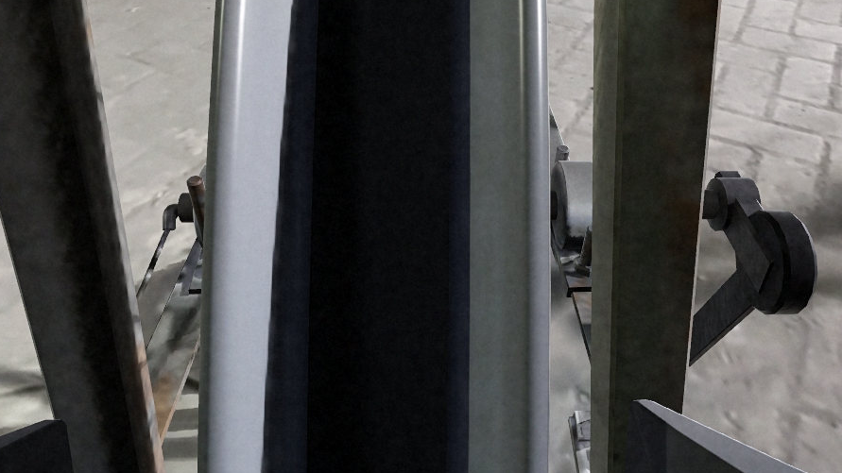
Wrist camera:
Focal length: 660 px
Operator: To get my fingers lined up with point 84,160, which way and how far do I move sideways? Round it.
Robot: Left 9 centimetres.
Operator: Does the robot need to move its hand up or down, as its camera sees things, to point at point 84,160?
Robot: Up.
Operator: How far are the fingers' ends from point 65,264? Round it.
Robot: Roughly 15 centimetres.
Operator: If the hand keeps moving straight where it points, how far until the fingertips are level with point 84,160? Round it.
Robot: Roughly 11 centimetres.
